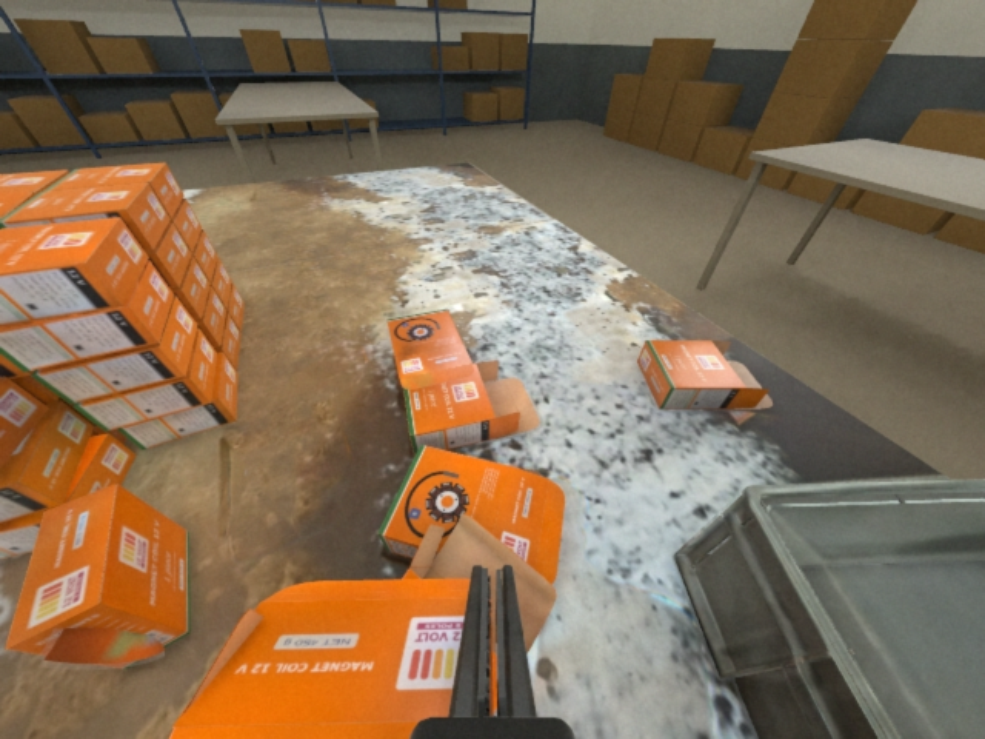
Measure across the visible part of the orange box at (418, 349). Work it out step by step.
Physical span ~ 10.3 cm
Edges: (394, 355), (461, 341)
Span in pixels = sqrt((461 - 394)**2 + (355 - 341)**2) = 68 px
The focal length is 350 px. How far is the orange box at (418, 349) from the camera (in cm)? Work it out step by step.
Distance = focal length * physical span / span in pixels = 350 * 10.3 / 68 = 53.0 cm
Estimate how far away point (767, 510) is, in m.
0.254
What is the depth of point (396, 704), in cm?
11.8
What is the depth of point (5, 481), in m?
0.309
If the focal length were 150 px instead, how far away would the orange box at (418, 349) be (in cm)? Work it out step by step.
Distance = focal length * physical span / span in pixels = 150 * 10.3 / 68 = 22.7 cm
